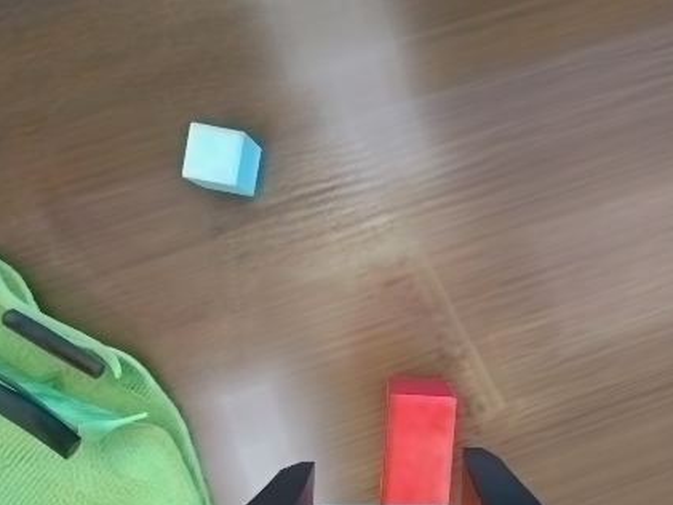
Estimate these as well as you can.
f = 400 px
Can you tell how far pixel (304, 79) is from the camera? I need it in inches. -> 8.0 in
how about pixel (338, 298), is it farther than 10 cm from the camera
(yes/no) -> yes
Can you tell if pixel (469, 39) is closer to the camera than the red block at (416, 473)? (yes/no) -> no
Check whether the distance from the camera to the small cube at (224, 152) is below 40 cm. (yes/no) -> yes
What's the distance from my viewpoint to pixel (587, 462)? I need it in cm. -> 17.7 cm
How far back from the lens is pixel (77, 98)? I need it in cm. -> 21.7 cm
